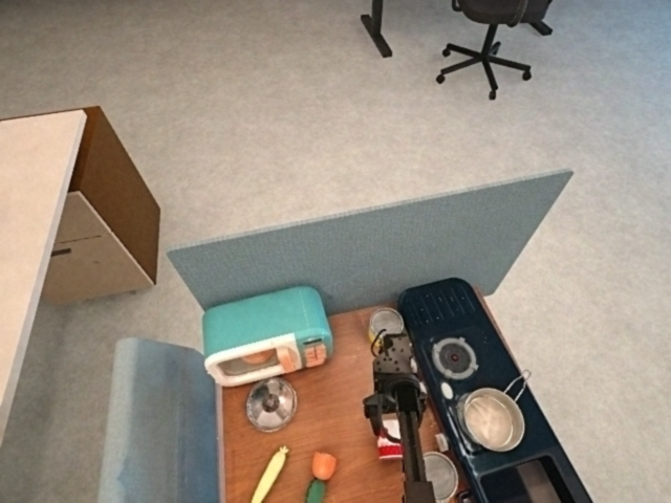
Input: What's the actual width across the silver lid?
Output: 9.9 centimeters
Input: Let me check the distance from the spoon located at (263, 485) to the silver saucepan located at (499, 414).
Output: 42.0 centimeters
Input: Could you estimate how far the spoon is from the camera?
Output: 62.8 centimeters
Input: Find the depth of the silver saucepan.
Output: 65.3 centimeters
